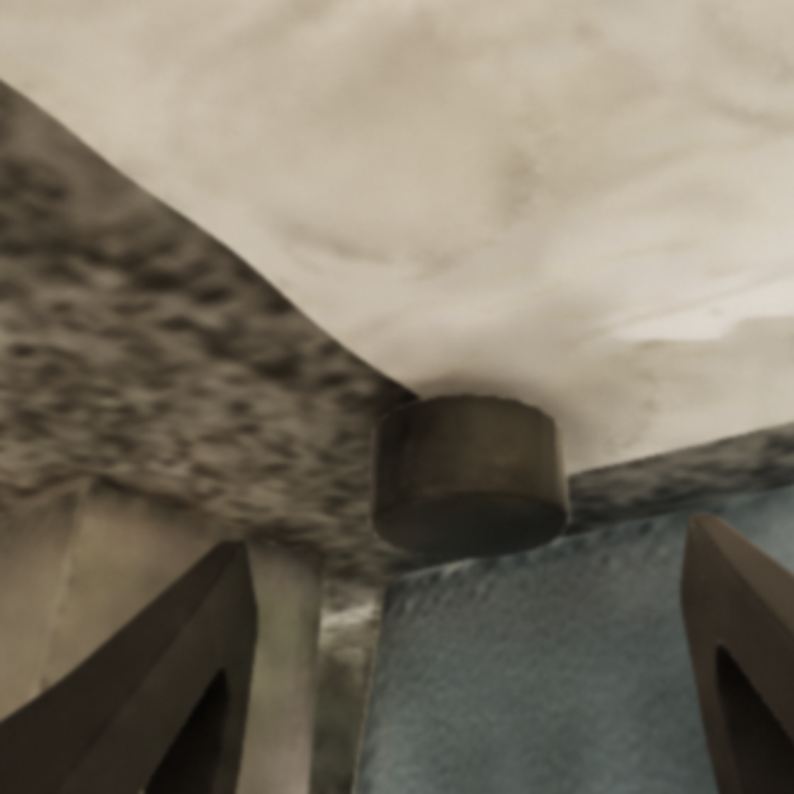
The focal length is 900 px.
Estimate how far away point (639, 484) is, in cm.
14.3
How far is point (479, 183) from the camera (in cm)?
7.9
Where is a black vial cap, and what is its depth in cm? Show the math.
Position in the image: (474, 462)
Edges: (369, 475), (565, 475)
Apparent size = 565 - 369 = 196 px
Physical size ~ 2.5 cm
Depth = focal length * physical size / apparent size = 900 * 2.5 / 196 = 11.5 cm
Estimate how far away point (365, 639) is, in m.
0.221
